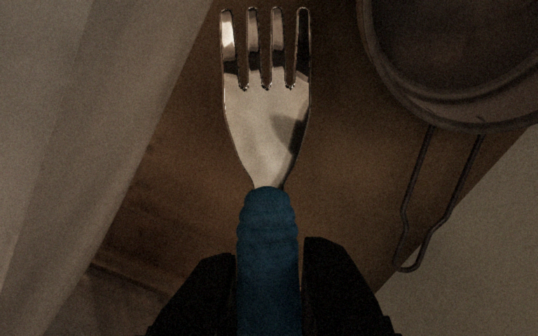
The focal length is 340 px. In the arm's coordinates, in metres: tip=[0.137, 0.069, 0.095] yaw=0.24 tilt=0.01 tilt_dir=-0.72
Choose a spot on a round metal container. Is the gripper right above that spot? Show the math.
Round metal container: at (471, 87)
Spot straight below the gripper: (268, 186)
Error right in the picture ~ 0.086 m
Error up in the picture ~ 0.050 m
Picture right, in the arm's axes = (cos(yaw), sin(yaw)) = (cos(0.24), sin(0.24)) = (0.971, 0.238)
Picture up, in the arm's axes = (-sin(yaw), cos(yaw)) = (-0.238, 0.971)
Move = error right * picture right + error up * picture up = 0.086 * (0.971, 0.238) + 0.050 * (-0.238, 0.971) = (0.072, 0.069) m
Target = tip + move = (0.137, 0.069) + (0.072, 0.069) = (0.209, 0.138) m
Length of the move = sqrt(0.072**2 + 0.069**2) = 0.100 m
Lined up (within 0.02 m)? 0.100 >= 0.02, so no
